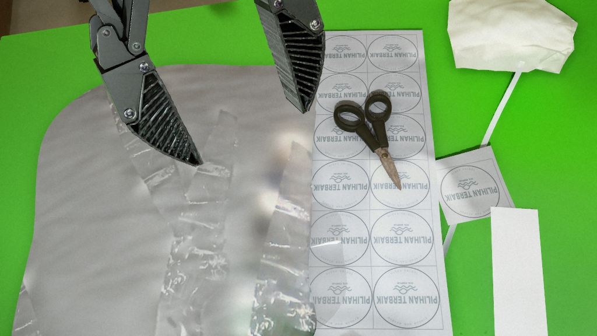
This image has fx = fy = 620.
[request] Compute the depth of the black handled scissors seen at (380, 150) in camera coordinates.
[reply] About 52.0 cm.
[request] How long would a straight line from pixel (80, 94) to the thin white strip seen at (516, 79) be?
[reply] Straight line: 40.2 cm.
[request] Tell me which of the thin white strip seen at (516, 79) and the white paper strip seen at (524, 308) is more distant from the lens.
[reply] The thin white strip is the farther one.
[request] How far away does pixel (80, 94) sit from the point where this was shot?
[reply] Somewhere near 59.0 cm.
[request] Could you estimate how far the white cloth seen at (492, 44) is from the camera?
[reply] I'd say 56.3 cm.
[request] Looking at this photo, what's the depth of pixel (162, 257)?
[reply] I'd say 45.5 cm.
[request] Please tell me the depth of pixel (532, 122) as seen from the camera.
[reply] The camera is 53.4 cm from pixel (532, 122).
